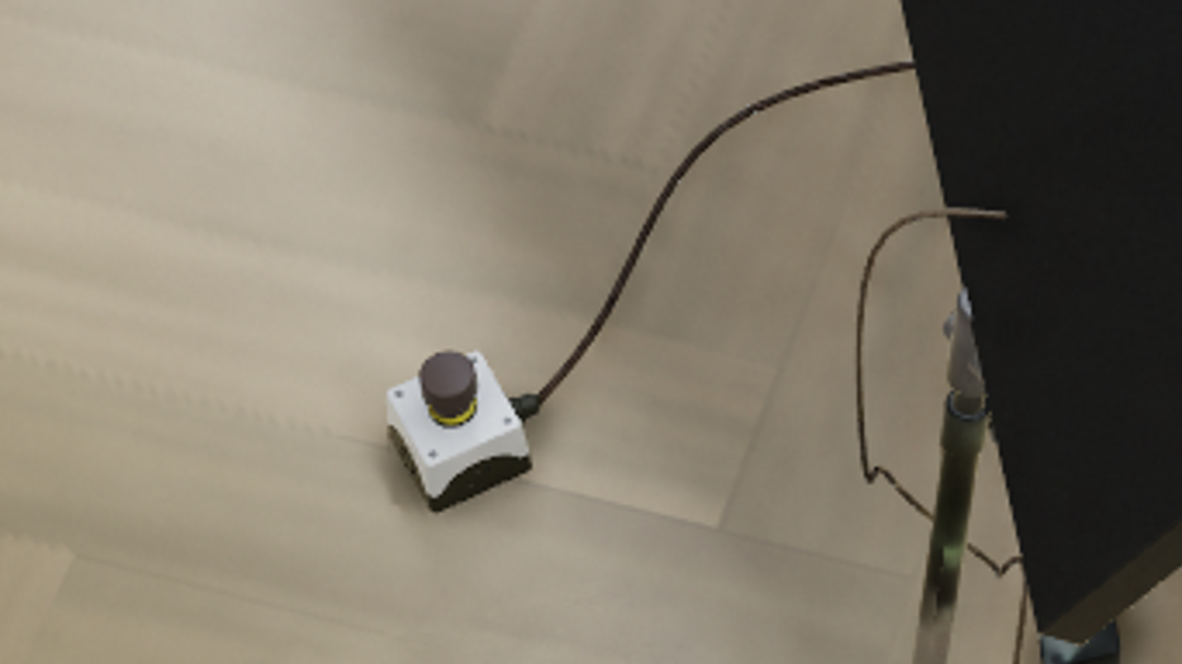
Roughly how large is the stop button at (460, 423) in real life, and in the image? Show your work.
Real size ~ 9.5 cm
Edges: (397, 455), (512, 397)
Apparent size = sqrt((512 - 397)**2 + (455 - 397)**2) = 129 px
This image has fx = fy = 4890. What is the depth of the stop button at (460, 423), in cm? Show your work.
Depth = focal length * real size / apparent size = 4890 * 9.5 / 129 = 360.1 cm
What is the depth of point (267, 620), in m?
3.37
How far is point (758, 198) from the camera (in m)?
3.60
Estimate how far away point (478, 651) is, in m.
3.35
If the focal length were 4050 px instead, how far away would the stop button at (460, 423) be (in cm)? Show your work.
Depth = focal length * real size / apparent size = 4050 * 9.5 / 129 = 298.3 cm
